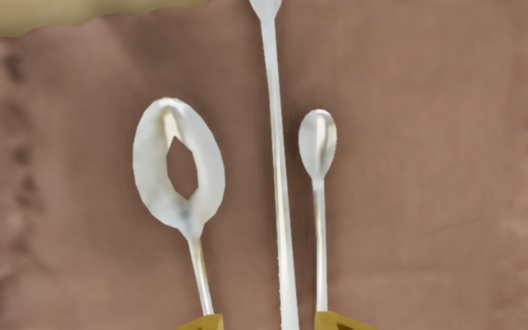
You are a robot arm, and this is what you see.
Relative to the gripper, how far over to the left or right is the surface at (185, 101)?
Answer:
Left: 26 millimeters.
What's the forward offset of the surface at (180, 57) from the fingertips along the tool axis?
Answer:
34 millimeters.
Need to know: does aligning with the surface at (2, 238) require a leftward move of the jaws? Return a boolean.
Answer:
True
